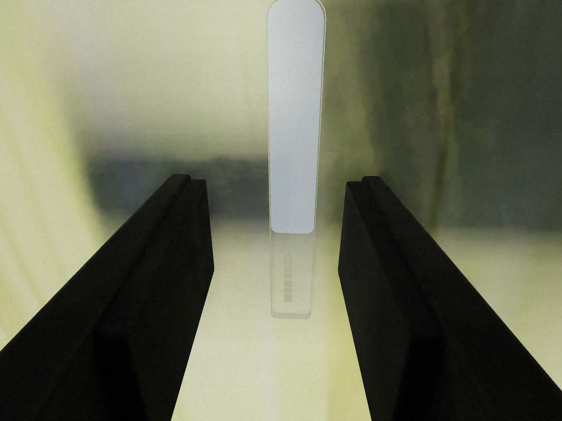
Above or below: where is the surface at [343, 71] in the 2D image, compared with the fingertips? Above.
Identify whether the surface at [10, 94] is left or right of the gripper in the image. Left.
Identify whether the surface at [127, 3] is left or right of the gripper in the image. Left.
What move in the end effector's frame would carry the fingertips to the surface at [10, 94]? 6.5 centimetres to the left, 2.4 centimetres up, 2.5 centimetres forward.
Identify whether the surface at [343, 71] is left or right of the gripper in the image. Right.
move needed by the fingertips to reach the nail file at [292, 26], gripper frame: 0.4 centimetres to the right, 3.8 centimetres up, 1.8 centimetres forward.
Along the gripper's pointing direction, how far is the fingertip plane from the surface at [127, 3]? 2.3 centimetres.
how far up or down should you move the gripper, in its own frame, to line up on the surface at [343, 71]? 2.9 centimetres up.
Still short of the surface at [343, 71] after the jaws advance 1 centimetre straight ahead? Yes.
